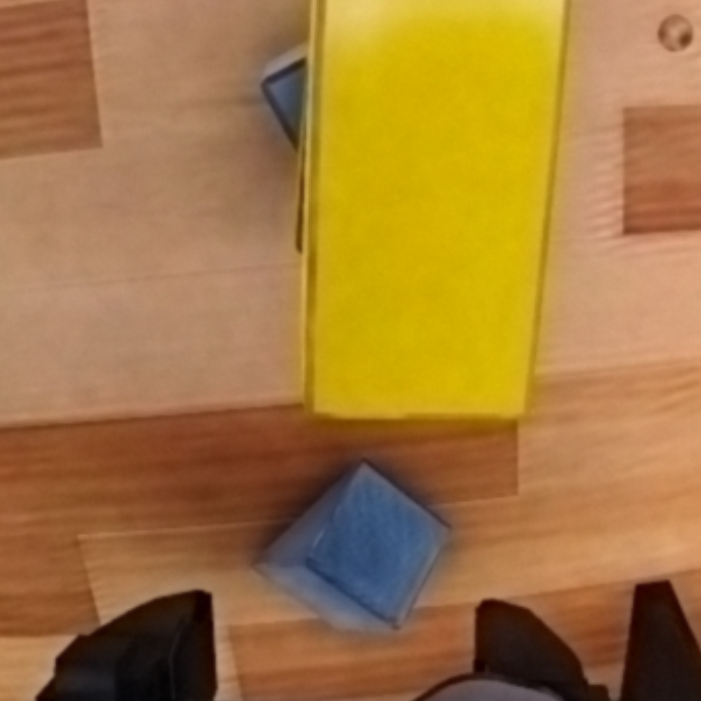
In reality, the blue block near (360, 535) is 32 millimetres wide.
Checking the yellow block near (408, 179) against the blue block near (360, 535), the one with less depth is the yellow block.
